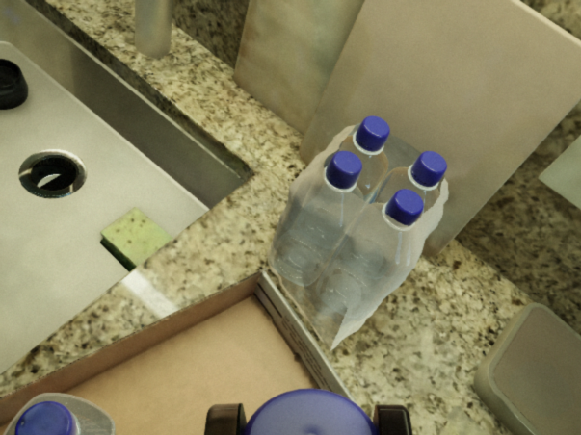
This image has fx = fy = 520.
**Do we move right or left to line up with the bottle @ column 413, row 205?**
right

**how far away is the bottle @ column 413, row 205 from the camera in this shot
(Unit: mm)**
451

